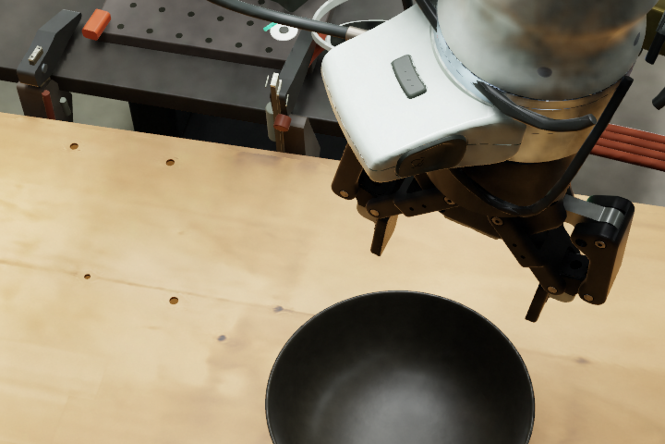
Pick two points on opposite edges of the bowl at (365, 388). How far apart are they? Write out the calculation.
Actual size ~ 17.1 cm
Edge pixels: (265, 407), (534, 407)
Size in the image = 534 - 265 = 269 px
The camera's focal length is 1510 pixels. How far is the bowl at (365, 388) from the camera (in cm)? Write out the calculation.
Depth = focal length * actual size / size in the image = 1510 * 17.1 / 269 = 96.0 cm
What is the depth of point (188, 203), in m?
1.154
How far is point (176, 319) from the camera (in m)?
1.091
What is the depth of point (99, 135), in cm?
120.4
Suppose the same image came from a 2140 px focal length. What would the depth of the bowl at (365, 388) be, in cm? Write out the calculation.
Depth = focal length * actual size / size in the image = 2140 * 17.1 / 269 = 136.0 cm
